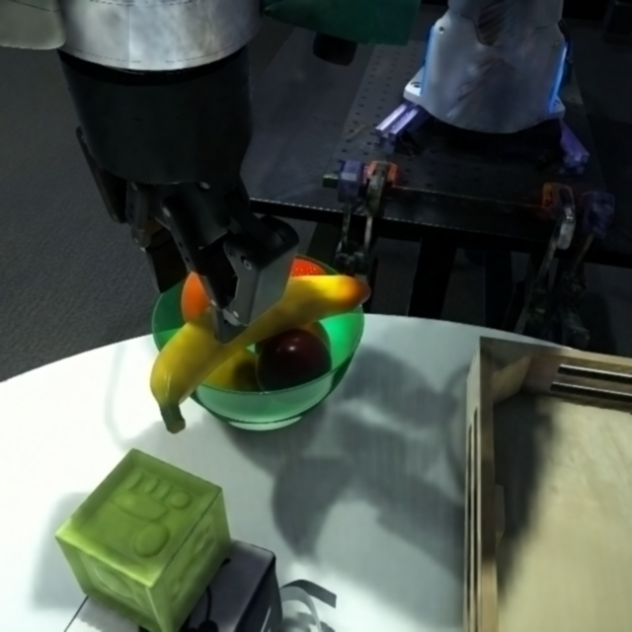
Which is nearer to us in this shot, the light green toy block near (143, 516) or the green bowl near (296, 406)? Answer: Going with the light green toy block.
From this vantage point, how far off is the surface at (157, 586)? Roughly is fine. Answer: I'd estimate 25 cm.
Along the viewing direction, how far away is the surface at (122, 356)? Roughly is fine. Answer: Its depth is about 52 cm.
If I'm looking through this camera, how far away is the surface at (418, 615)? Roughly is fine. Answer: I'd estimate 37 cm.
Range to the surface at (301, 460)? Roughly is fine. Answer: Roughly 45 cm from the viewpoint.
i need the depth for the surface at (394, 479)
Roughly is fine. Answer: The camera is 44 cm from the surface at (394, 479).
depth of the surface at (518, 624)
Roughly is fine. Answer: 36 cm or so.
